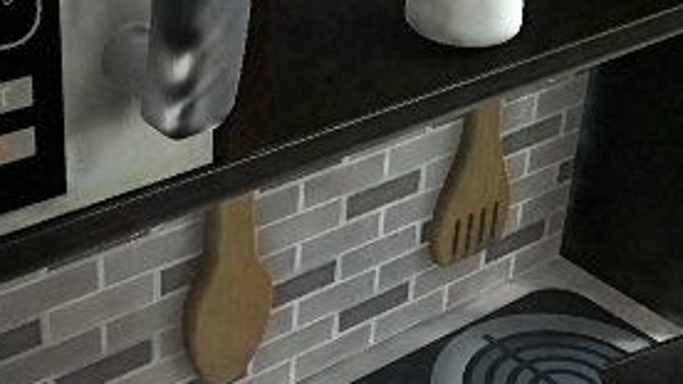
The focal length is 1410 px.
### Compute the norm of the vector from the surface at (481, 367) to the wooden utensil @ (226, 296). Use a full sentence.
The wooden utensil @ (226, 296) lies at a distance from the surface at (481, 367) of about 5.5 inches.

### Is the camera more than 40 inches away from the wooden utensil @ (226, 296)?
No.

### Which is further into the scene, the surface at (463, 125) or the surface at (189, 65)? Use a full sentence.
Given the surface at (463, 125) and the surface at (189, 65), the farther one from the lens is the surface at (463, 125).

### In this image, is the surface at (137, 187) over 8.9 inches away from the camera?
Yes.

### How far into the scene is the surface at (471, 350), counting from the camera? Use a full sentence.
In this image, the depth of the surface at (471, 350) is roughly 24.7 inches.

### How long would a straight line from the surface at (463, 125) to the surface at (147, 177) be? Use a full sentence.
Taking depth into account, the surface at (463, 125) and the surface at (147, 177) are 11.4 inches apart.

